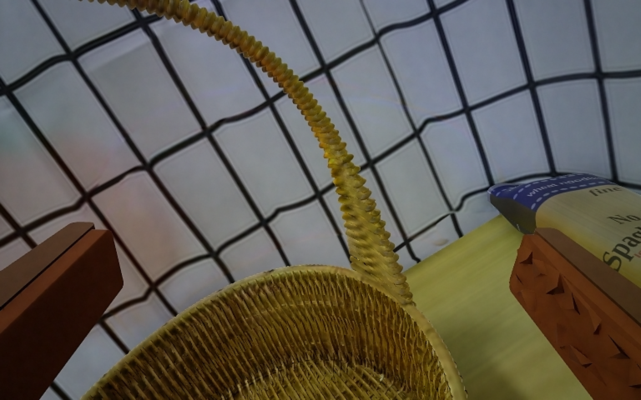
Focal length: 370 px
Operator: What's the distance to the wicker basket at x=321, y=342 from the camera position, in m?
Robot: ~0.283 m
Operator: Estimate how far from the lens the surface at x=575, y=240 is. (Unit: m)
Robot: ~0.252 m
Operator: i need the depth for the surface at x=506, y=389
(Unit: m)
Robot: ~0.223 m
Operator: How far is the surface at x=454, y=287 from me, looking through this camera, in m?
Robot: ~0.315 m
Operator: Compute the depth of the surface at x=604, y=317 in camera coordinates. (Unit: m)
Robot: ~0.048 m
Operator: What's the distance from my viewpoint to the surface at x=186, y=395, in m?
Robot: ~0.286 m
